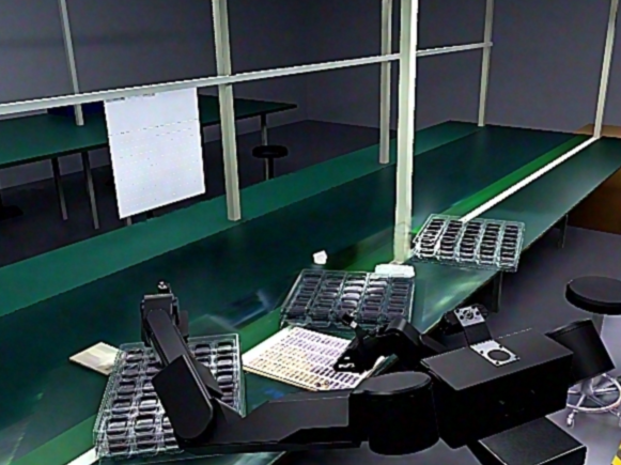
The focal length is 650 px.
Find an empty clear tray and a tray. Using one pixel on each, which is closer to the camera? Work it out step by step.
Empty clear tray: at (314, 304), depth ≈ 192.3 cm
Tray: at (492, 264), depth ≈ 231.0 cm
Comparison: 192.3 < 231.0
Closer to the camera: empty clear tray
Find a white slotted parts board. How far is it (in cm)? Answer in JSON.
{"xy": [297, 368], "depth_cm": 167.7}
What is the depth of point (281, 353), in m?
1.748
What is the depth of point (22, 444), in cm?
140.6
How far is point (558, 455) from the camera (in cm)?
107.6
